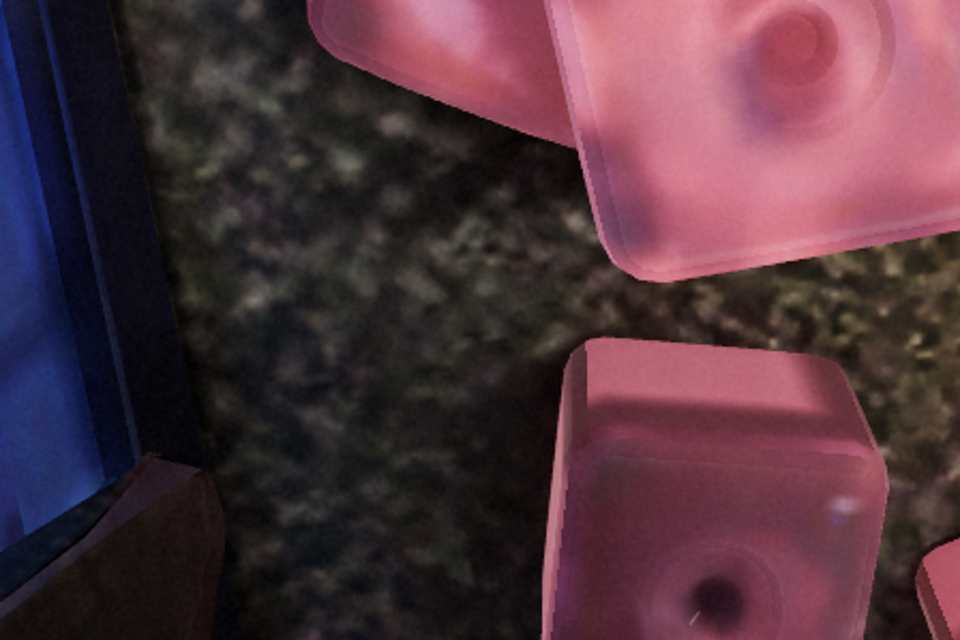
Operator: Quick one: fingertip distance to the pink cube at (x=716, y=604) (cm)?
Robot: The pink cube at (x=716, y=604) is 14.3 centimeters away.
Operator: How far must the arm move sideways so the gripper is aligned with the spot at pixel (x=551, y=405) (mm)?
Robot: Should be 19 millimeters left.
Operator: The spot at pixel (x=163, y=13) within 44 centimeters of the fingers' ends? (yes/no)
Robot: Yes
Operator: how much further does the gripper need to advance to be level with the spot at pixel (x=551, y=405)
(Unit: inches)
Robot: 4.3 inches in the pointing direction.
